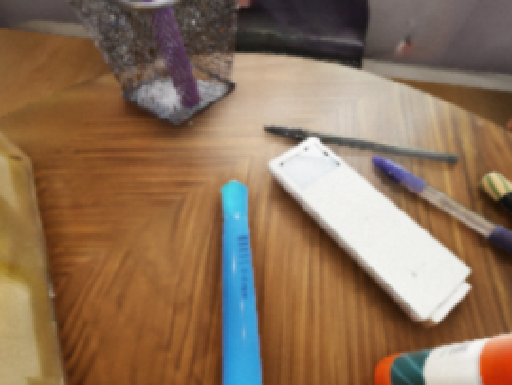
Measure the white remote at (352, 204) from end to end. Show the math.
True span ≈ 12.8 cm
Opposite edges: (294, 146), (445, 297)
Span in pixels = √((445 − 294)² + (297 − 146)²) = 214 px
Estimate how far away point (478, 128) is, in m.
0.243
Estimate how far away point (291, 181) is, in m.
0.197
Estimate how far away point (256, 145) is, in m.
0.236
